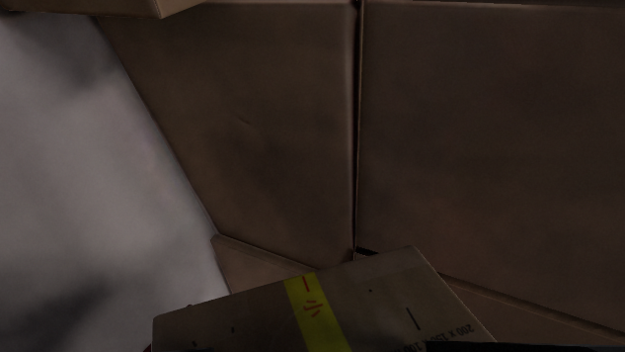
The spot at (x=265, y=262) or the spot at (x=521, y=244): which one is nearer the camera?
The spot at (x=521, y=244).

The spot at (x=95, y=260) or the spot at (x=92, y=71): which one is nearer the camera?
The spot at (x=92, y=71).

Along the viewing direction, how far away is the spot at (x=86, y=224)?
29.1cm.

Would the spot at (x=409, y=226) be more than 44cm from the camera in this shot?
No.

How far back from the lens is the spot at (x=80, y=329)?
31.0cm.

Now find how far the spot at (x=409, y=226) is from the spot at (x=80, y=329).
35.5cm.

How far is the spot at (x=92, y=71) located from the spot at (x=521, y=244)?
39.5cm.

